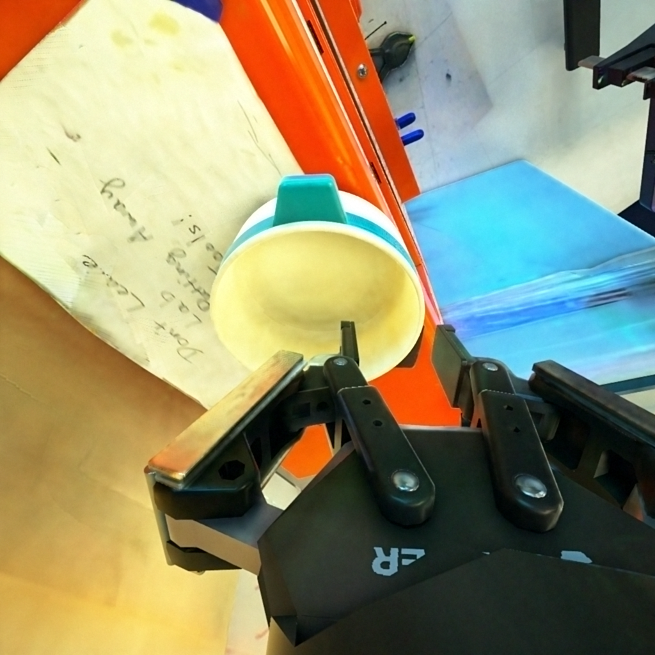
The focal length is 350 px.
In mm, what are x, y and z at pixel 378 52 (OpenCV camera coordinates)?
(134, -727, 931)

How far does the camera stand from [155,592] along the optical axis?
1.091 feet

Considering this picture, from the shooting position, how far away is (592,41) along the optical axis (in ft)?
2.784

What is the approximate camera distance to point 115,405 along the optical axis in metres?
0.363

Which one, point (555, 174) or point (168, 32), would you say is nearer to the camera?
point (168, 32)

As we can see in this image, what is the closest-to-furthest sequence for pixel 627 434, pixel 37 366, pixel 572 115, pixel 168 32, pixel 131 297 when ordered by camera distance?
pixel 627 434 < pixel 168 32 < pixel 131 297 < pixel 37 366 < pixel 572 115

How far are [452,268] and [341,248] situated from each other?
644 millimetres

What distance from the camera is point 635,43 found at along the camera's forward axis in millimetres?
416

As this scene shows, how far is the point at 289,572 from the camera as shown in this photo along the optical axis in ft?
0.201

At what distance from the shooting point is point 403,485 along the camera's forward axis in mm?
69

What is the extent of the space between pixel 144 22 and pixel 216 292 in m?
0.129

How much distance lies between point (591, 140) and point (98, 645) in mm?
1519

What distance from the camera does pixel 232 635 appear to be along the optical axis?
1.319 ft

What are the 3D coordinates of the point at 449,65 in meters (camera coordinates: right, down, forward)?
(0.336, -0.717, 0.966)

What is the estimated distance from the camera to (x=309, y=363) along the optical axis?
0.135m

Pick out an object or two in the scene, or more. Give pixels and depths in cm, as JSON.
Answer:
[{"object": "spring clamp", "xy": [398, 44], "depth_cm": 91.4}, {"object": "black bar clamp", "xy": [625, 72], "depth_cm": 39.3}]

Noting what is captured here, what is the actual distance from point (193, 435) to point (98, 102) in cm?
19.8

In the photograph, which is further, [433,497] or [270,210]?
[270,210]
